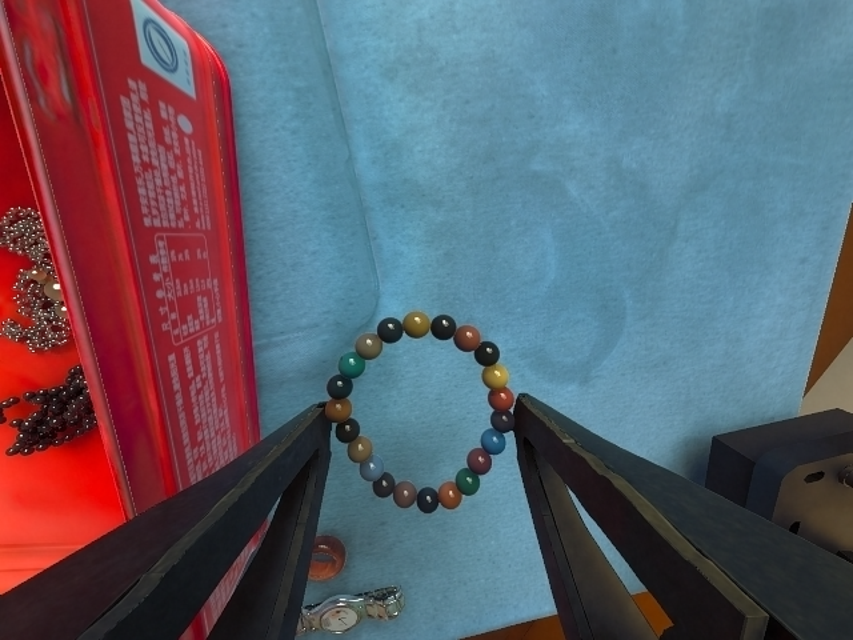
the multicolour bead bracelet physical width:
5.8 centimeters
